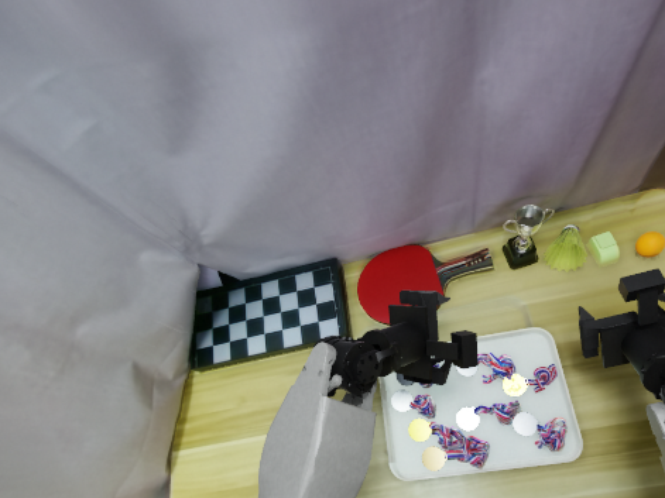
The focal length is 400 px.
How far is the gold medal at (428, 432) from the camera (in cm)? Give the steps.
Real size ≈ 9.8 cm
Edge pixels: (408, 427), (464, 441)
Size in pixels = sqrt((464 - 408)^2 + (441 - 427)^2) = 58 px
Distance from the camera = focal length * real size / size in pixels = 400 * 9.8 / 58 = 67.6 cm
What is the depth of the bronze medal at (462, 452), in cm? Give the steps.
Real size ≈ 11.2 cm
Edge pixels: (422, 454), (489, 452)
Size in pixels = sqrt((489 - 422)^2 + (454 - 452)^2) = 67 px
Distance from the camera = focal length * real size / size in pixels = 400 * 11.2 / 67 = 66.9 cm
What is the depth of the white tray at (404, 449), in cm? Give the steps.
Real size ≈ 32.0 cm
Edge pixels: (382, 415), (568, 392)
Size in pixels = sqrt((568 - 382)^2 + (415 - 392)^2) = 187 px
Distance from the camera = focal length * real size / size in pixels = 400 * 32.0 / 187 = 68.4 cm
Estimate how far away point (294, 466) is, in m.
0.414
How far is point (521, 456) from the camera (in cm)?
66.7
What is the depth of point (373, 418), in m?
0.475
